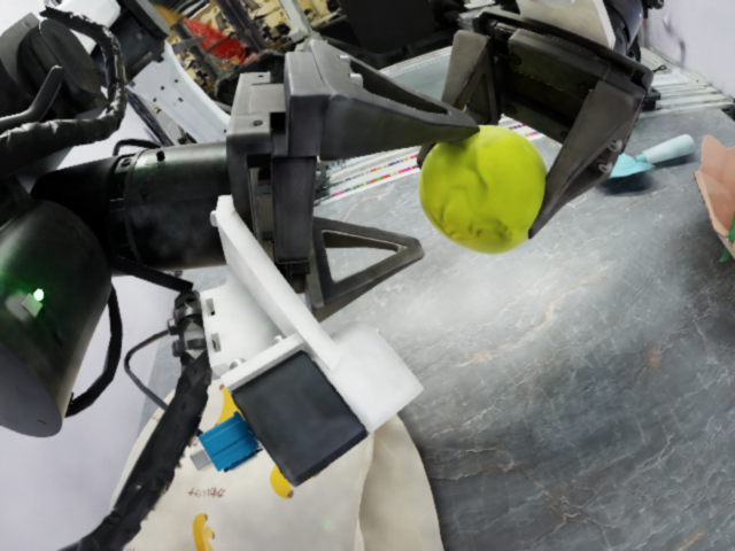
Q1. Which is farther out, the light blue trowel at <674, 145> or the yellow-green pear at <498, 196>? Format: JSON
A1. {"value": "light blue trowel"}

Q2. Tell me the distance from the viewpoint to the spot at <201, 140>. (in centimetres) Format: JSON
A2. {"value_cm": 37.4}

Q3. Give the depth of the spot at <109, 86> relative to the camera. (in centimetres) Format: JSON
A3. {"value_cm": 10.8}

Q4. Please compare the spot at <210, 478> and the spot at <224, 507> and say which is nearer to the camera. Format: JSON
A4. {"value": "spot at <224, 507>"}

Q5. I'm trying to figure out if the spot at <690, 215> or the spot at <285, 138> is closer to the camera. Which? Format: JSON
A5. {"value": "spot at <285, 138>"}

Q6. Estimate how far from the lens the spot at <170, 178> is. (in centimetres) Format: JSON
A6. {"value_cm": 10.4}

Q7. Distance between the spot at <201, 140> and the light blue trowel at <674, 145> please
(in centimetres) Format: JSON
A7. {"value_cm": 63.8}

